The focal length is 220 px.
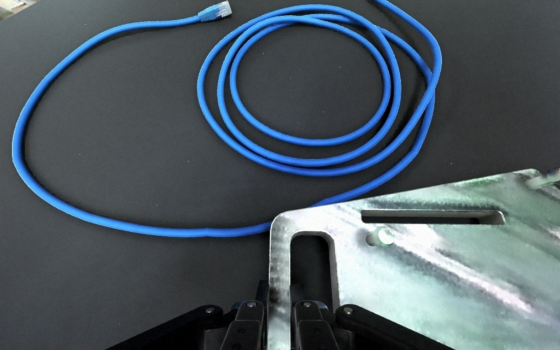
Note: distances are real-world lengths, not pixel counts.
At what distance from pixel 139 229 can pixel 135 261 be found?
0.024 m

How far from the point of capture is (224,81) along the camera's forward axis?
9.07 inches

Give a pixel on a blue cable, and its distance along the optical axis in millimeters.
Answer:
(429,76), 232 millimeters

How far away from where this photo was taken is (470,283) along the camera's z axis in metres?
0.142

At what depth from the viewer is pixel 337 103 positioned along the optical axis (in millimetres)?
227

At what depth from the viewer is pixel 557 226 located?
0.512 feet

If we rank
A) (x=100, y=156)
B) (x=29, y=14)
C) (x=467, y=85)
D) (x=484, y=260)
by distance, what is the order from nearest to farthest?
(x=484, y=260) → (x=100, y=156) → (x=467, y=85) → (x=29, y=14)

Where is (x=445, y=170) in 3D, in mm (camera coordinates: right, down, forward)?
(147, -4, 198)

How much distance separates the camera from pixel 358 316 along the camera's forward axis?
0.314 feet

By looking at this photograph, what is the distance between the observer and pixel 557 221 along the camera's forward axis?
6.20 inches

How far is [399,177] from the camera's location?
19.5cm

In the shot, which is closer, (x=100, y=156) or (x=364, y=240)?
(x=364, y=240)

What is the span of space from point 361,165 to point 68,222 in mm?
247

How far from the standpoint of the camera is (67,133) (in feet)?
0.708

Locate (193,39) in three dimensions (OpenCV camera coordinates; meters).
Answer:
(-0.103, -0.161, 0.266)

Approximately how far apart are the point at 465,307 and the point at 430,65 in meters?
0.236

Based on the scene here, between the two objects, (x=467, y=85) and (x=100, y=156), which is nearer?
(x=100, y=156)

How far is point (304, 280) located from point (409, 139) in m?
0.159
